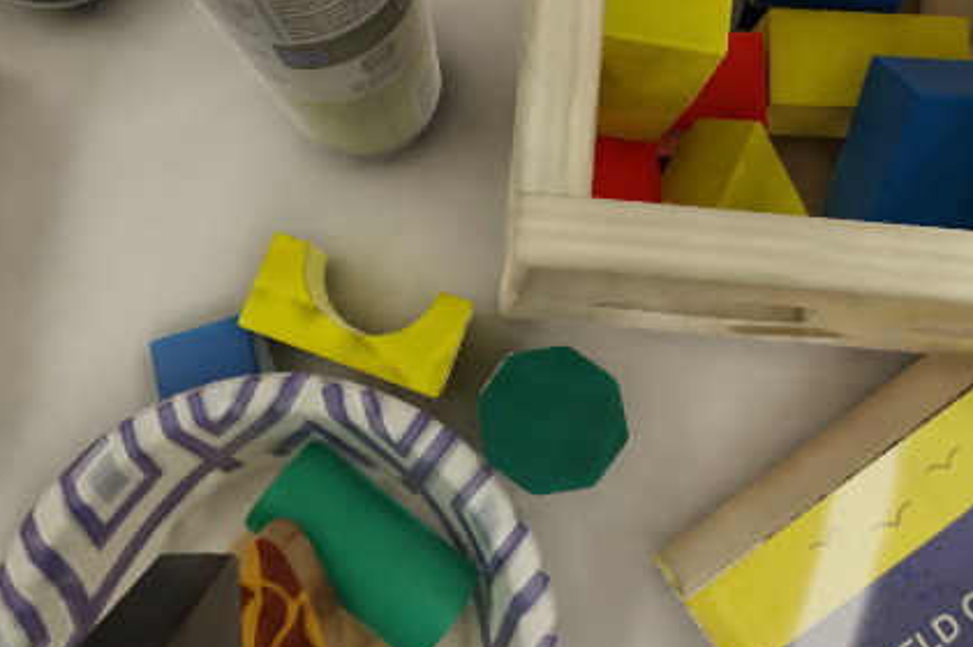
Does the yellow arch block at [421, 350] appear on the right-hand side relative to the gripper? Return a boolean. False
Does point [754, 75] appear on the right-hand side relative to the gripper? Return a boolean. True
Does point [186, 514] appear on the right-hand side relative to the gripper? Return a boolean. False
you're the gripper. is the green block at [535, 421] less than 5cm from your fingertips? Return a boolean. False
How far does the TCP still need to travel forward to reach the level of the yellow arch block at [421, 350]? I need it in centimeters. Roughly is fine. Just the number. 13
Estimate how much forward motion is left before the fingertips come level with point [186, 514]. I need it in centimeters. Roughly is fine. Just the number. 14
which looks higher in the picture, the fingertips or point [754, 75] Point [754, 75]
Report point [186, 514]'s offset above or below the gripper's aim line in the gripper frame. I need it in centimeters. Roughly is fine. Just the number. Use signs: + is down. 5
